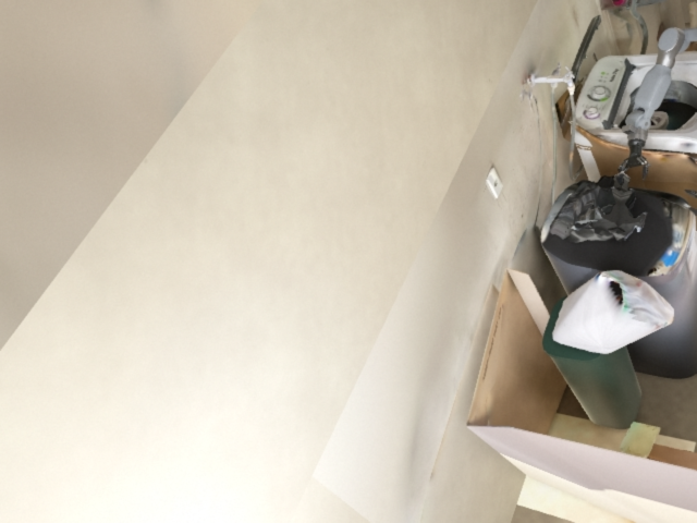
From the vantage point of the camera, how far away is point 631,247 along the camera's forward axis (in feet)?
9.27

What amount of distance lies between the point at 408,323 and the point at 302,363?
563 mm

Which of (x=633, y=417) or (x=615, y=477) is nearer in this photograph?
(x=615, y=477)

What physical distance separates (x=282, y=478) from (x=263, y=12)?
1.31 meters

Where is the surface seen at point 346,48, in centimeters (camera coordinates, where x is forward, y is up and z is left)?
(211.6, 65.3, 0.5)

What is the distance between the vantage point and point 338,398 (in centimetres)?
219.4

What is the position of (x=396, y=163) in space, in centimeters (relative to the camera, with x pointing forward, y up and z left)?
(236.0, 33.3, -16.6)

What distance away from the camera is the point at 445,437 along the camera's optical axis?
2.74 meters

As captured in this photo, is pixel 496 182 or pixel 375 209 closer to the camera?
pixel 375 209

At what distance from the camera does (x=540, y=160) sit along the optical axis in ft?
10.71

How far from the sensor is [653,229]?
2.84 metres

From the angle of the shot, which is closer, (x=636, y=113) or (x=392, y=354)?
(x=392, y=354)

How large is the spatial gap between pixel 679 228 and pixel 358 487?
1.67m

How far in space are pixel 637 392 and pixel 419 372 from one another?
1326 millimetres

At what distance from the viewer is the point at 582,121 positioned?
327.8 cm

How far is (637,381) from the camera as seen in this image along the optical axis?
3.26 metres

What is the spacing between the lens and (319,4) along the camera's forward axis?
2009 mm
